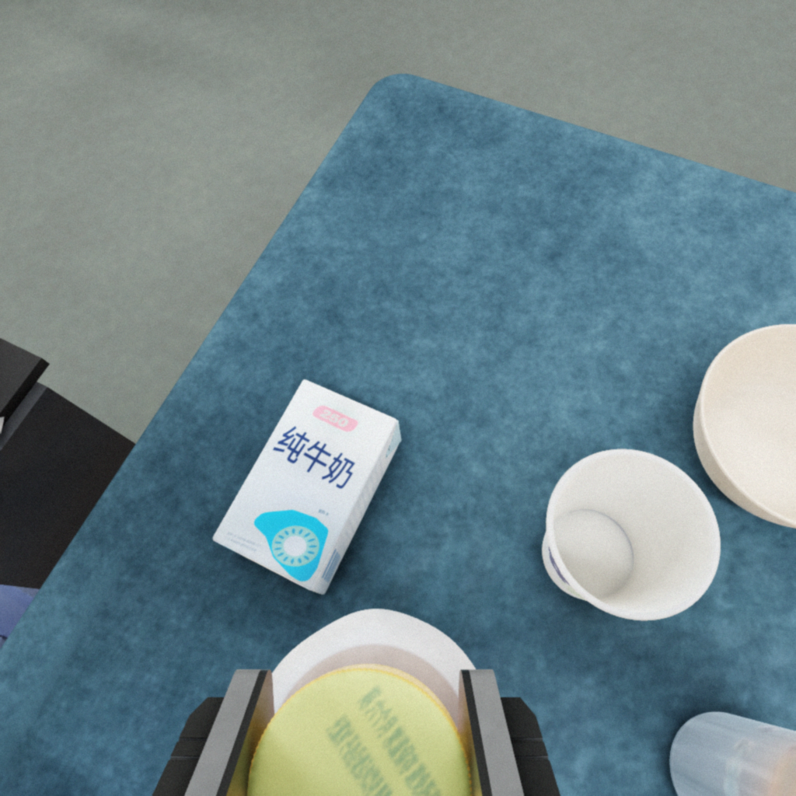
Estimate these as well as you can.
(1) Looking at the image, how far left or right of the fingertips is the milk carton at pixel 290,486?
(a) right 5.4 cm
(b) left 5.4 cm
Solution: (b) left 5.4 cm
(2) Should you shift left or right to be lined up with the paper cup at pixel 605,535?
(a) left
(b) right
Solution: (b) right
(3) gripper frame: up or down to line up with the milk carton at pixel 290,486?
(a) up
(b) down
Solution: (b) down
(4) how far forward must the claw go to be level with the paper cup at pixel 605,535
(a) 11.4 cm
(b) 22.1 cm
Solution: (b) 22.1 cm
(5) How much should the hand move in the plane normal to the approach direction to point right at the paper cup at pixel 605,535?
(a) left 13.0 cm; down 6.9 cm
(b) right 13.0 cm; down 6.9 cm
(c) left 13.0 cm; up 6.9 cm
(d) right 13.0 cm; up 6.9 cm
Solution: (b) right 13.0 cm; down 6.9 cm
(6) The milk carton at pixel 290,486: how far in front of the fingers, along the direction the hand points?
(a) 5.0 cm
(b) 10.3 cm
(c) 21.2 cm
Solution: (c) 21.2 cm
